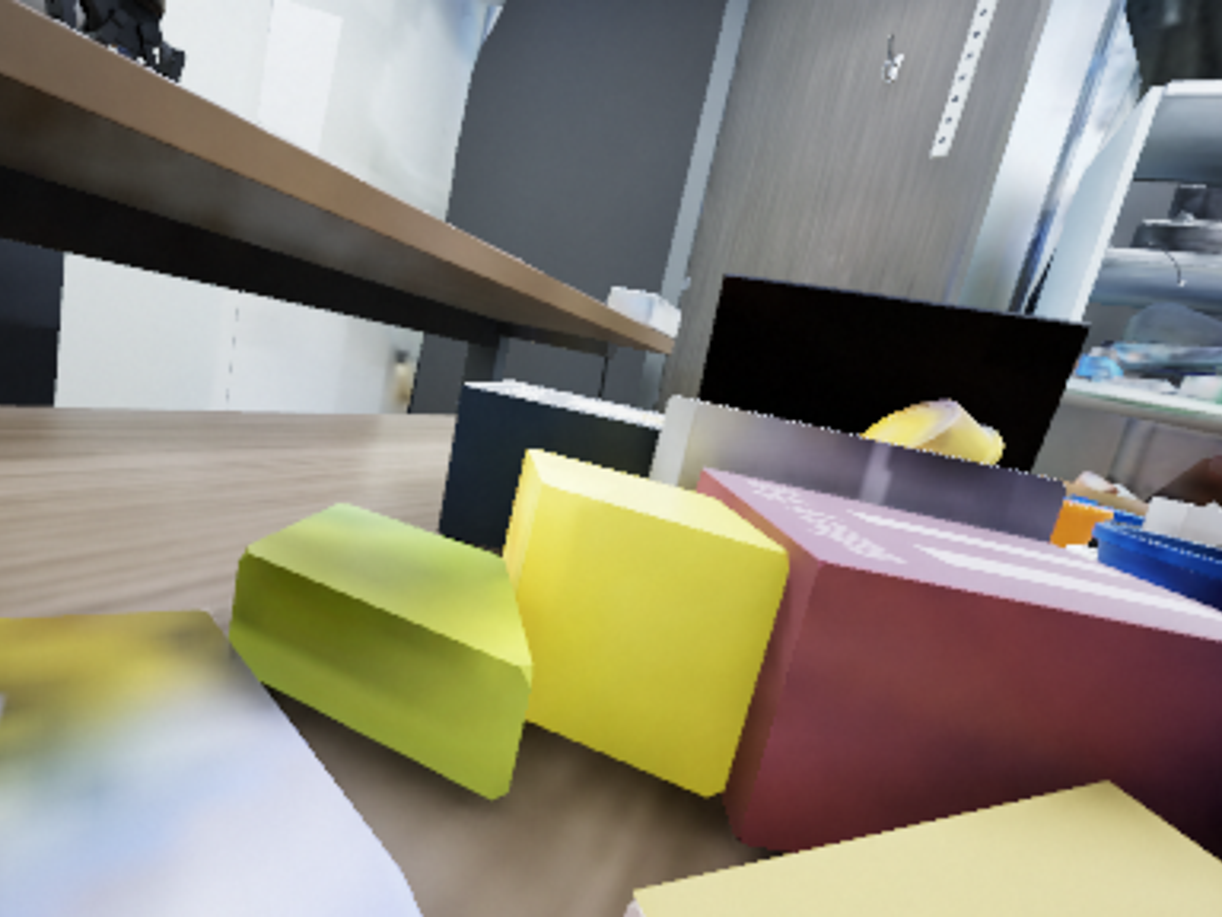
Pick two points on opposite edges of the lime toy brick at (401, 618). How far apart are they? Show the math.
Actual size ≈ 3.6 cm
Opposite edges: (348, 725), (442, 538)
Size in pixels = √((442 - 348)² + (725 - 538)²) = 209 px
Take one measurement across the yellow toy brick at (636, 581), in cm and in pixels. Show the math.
Actual size ≈ 4.5 cm
Opposite edges: (588, 744), (666, 483)
Size in pixels = √((666 - 588)² + (744 - 483)²) = 272 px
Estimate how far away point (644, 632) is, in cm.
8.4
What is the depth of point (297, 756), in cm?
6.8
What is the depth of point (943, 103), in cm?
138.9
